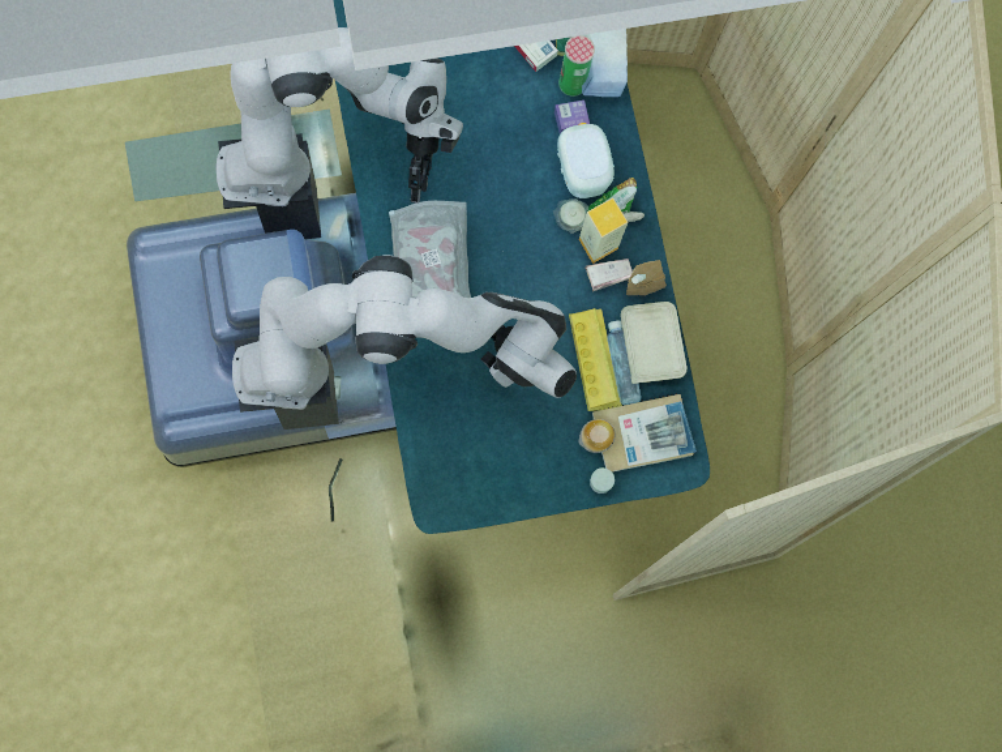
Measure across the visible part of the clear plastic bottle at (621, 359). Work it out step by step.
Physical span ≈ 18.3 cm
Opposite edges: (615, 327), (631, 403)
Span in the image = √((631 - 615)² + (403 - 327)²) = 78 px
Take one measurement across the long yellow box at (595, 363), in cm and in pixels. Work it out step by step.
Physical span ≈ 24.0 cm
Opposite edges: (584, 311), (605, 409)
Span in the image = √((605 - 584)² + (409 - 311)²) = 100 px
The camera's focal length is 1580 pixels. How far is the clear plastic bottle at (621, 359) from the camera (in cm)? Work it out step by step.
Depth = focal length · physical span / span in the image = 1580 · 18.3 / 78 = 370.7 cm
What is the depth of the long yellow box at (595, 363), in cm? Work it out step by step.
Depth = focal length · physical span / span in the image = 1580 · 24.0 / 100 = 379.2 cm
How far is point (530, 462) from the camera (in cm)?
368.2
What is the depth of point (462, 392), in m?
3.71
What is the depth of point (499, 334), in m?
3.55
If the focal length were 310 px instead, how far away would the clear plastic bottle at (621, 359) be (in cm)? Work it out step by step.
Depth = focal length · physical span / span in the image = 310 · 18.3 / 78 = 72.7 cm
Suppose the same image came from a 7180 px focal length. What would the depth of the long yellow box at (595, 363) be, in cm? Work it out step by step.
Depth = focal length · physical span / span in the image = 7180 · 24.0 / 100 = 1723.2 cm
